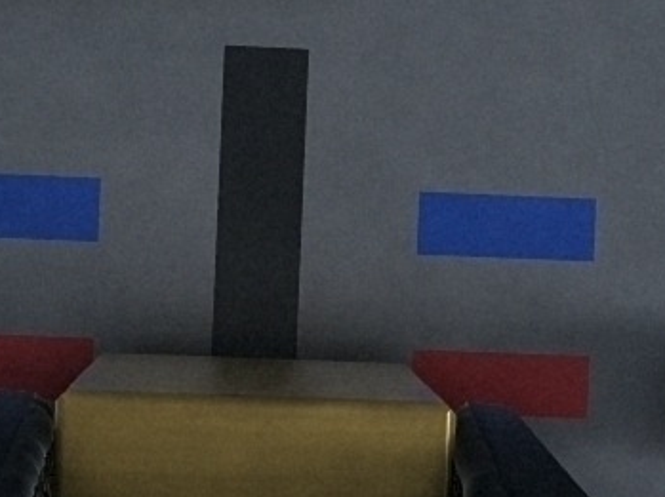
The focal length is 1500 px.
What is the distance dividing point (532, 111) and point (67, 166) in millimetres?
44

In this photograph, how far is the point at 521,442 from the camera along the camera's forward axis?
0.371ft

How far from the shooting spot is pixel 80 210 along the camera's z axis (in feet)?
0.460

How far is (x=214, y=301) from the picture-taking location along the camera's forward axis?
0.141 meters

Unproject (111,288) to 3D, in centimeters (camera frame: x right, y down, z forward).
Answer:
(-2.1, 0.4, 14.1)

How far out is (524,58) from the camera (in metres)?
0.142

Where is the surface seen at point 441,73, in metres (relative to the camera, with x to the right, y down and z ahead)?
(0.010, -0.017, 0.142)

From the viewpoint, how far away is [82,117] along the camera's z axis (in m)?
0.140

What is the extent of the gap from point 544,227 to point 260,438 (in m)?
0.043

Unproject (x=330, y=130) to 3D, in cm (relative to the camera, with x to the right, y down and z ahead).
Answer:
(0.0, -1.1, 14.1)

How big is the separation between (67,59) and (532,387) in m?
0.054

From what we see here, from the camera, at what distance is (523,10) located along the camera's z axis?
142 millimetres

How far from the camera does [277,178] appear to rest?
14.1cm

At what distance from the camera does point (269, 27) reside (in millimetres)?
141

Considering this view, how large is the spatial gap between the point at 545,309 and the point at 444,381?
0.039 feet

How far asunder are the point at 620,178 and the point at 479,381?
2.4cm

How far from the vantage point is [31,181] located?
14.0cm
